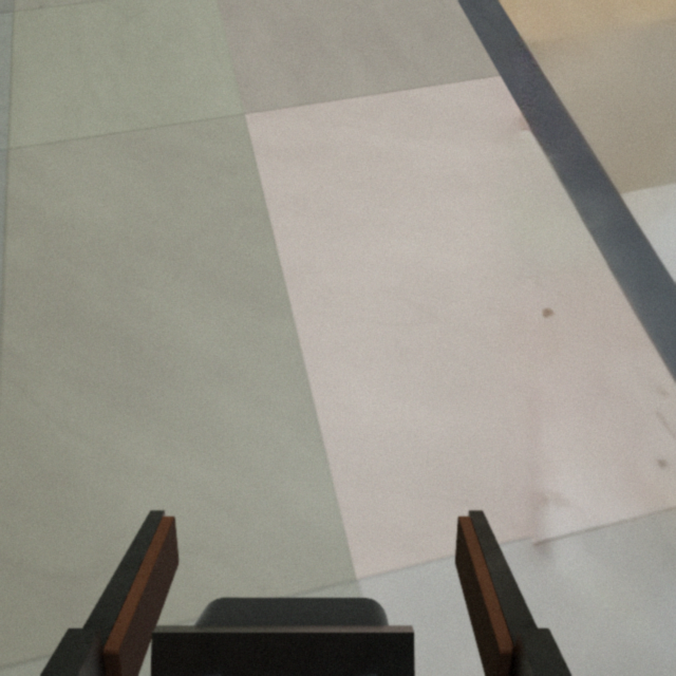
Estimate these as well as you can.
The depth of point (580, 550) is 57 centimetres.
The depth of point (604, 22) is 98 centimetres.
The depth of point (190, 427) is 63 centimetres.
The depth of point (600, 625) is 54 centimetres.
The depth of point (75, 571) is 56 centimetres.
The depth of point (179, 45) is 94 centimetres.
